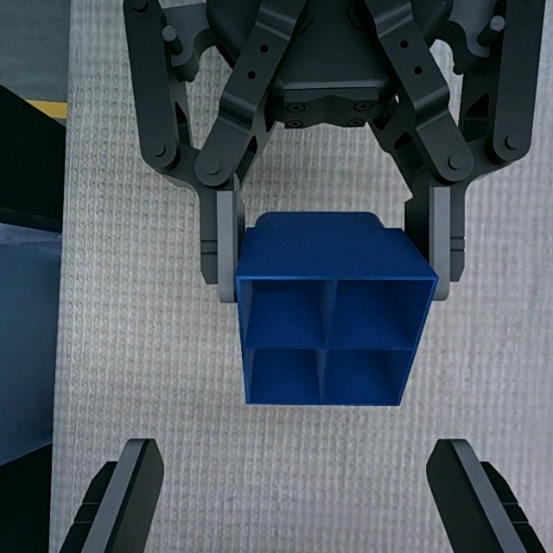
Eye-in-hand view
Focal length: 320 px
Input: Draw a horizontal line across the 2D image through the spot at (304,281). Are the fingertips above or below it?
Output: Below
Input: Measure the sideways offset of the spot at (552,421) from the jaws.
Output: Right 9.1 inches
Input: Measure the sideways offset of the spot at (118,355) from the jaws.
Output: Left 5.7 inches
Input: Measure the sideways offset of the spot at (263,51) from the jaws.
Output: Left 0.4 inches
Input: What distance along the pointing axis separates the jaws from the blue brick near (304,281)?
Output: 2.3 inches
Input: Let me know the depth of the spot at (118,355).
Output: 11.1 inches
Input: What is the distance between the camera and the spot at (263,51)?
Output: 4.1 inches
